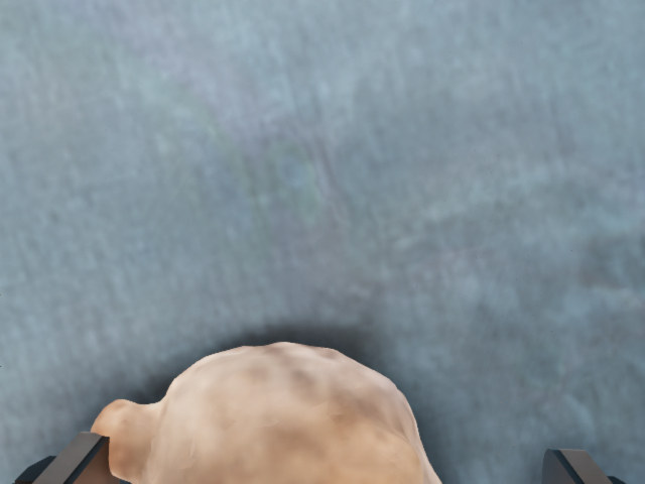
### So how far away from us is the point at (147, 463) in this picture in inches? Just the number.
5.2

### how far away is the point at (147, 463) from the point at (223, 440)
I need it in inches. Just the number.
0.8

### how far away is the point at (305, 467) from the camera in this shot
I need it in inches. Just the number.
4.6

